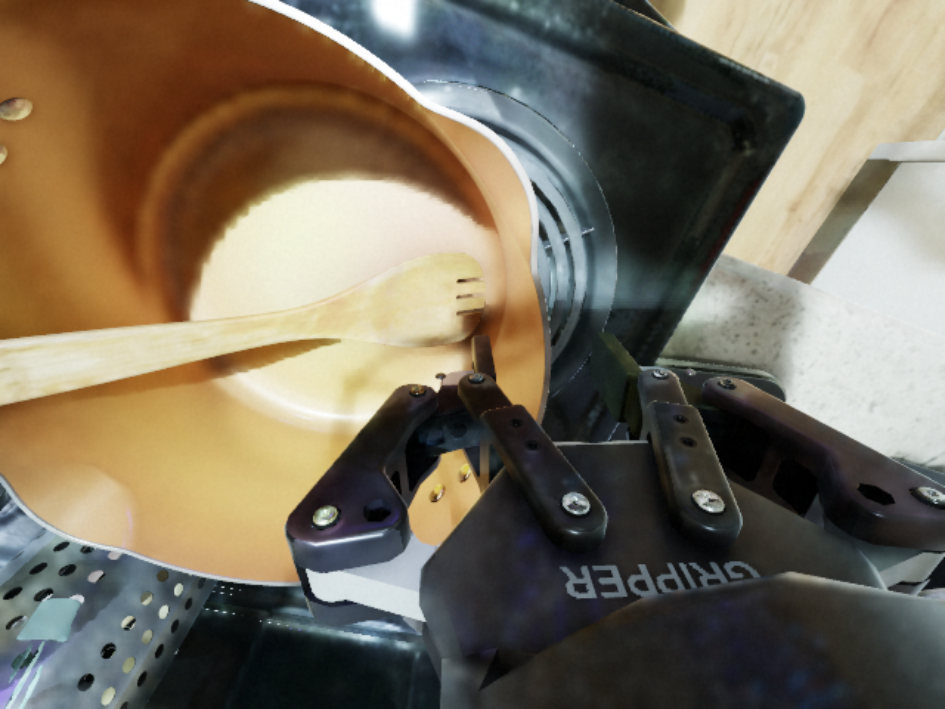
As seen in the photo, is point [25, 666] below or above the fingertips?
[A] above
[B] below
B
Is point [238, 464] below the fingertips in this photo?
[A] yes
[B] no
A
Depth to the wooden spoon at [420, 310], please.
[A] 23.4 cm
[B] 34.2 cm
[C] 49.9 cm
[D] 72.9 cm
A
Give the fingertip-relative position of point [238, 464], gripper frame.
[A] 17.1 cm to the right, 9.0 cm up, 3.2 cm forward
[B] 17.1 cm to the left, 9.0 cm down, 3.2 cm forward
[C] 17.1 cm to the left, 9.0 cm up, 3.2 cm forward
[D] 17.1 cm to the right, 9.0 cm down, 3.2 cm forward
B
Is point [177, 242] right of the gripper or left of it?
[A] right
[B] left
B
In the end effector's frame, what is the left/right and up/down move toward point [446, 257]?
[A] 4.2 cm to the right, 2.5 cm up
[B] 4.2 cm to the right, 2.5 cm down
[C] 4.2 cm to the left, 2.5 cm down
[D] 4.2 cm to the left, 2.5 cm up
D
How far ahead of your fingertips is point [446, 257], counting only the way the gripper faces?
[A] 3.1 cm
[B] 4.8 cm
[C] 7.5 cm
C
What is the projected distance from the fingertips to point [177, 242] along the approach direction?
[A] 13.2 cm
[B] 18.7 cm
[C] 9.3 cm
C
